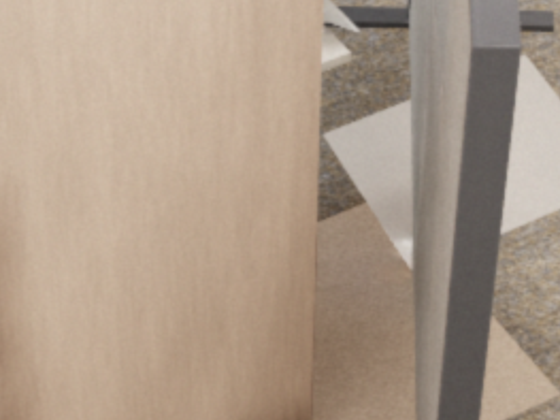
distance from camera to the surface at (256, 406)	2.27 metres
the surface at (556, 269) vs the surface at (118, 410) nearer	The surface at (118, 410)
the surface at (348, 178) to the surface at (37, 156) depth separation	0.77 metres
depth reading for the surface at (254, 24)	1.91 metres
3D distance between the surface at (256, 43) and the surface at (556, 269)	0.73 metres
